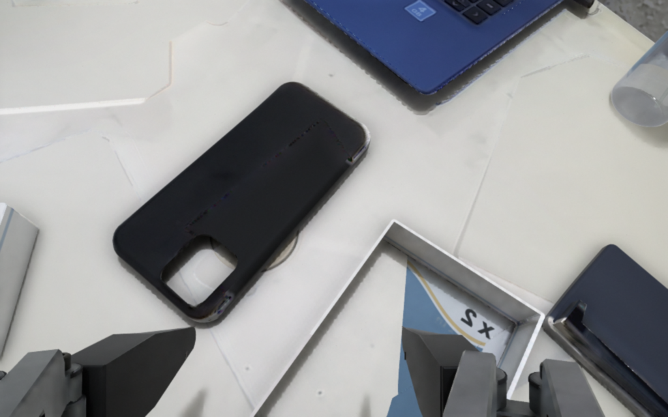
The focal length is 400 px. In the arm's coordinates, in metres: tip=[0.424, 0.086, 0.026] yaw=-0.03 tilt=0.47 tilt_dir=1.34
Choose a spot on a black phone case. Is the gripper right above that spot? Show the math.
Black phone case: at (264, 198)
Going straight down, the gripper lands at: (295, 351)
Error right in the picture ≈ -0.021 m
Error up in the picture ≈ 0.080 m
Picture right, in the arm's axes = (cos(yaw), sin(yaw)) = (cos(-0.03), sin(-0.03)) = (1.000, -0.030)
Picture up, in the arm's axes = (-sin(yaw), cos(yaw)) = (0.030, 1.000)
Move = error right × picture right + error up × picture up = -0.021 × (1.000, -0.030) + 0.080 × (0.030, 1.000) = (-0.019, 0.081) m
Target = tip + move = (0.424, 0.086) + (-0.019, 0.081) = (0.405, 0.167) m
Distance to move = √((-0.019)² + 0.081²) = 0.083 m
Lined up (within 0.02 m)? 0.083 ≥ 0.02, so no
